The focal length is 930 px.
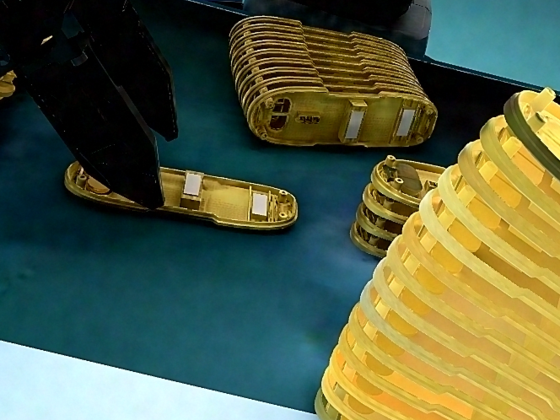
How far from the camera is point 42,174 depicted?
398 millimetres

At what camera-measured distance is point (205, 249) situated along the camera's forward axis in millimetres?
378

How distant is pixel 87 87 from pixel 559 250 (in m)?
0.175

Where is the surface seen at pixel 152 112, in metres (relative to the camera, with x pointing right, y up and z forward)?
(-0.055, 0.042, 0.405)

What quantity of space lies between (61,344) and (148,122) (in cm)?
12.2

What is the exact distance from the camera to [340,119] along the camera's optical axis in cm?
45.8

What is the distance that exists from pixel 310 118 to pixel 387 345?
0.183 m

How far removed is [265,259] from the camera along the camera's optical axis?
0.381 m

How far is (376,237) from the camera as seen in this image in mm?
396

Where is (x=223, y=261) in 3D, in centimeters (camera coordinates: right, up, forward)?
(-2.3, -2.1, 37.4)

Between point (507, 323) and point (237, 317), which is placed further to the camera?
point (237, 317)

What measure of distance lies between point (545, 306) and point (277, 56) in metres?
0.252

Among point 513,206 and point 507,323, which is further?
point 507,323

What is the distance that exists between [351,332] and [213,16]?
30.7 centimetres

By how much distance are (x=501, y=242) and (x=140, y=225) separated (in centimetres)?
17.8

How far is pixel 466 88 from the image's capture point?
0.555 m

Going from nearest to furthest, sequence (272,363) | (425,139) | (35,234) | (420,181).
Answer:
(272,363)
(35,234)
(420,181)
(425,139)

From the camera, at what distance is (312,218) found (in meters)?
0.411

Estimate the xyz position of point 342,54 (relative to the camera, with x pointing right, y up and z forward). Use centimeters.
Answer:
(3.3, 8.1, 48.4)

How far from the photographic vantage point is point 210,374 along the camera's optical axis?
0.323 meters

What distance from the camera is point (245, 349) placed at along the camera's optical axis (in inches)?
13.23

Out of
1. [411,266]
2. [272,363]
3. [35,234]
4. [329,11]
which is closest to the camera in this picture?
[411,266]

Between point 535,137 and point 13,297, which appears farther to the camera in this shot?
point 13,297
